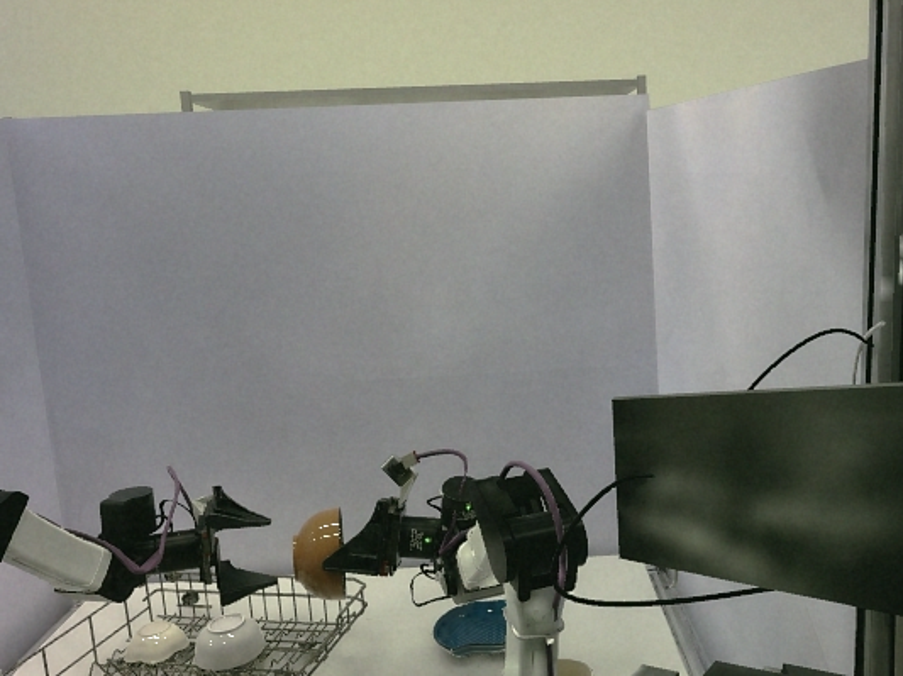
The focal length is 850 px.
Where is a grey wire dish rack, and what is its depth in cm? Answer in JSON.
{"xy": [302, 644], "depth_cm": 142.9}
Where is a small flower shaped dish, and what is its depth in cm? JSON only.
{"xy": [146, 641], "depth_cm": 140.0}
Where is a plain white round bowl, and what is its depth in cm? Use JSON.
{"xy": [216, 651], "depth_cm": 136.2}
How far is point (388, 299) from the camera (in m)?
1.654
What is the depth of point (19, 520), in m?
0.936
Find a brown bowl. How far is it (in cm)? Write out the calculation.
Pixel: (315, 531)
Edges: (316, 513), (321, 599)
Span in the image = sqrt((321 - 316)^2 + (599 - 513)^2) = 86 px
True span: about 11.7 cm
Depth = focal length * true span / span in the image = 850 * 11.7 / 86 = 115.6 cm
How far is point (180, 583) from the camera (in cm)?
171.4
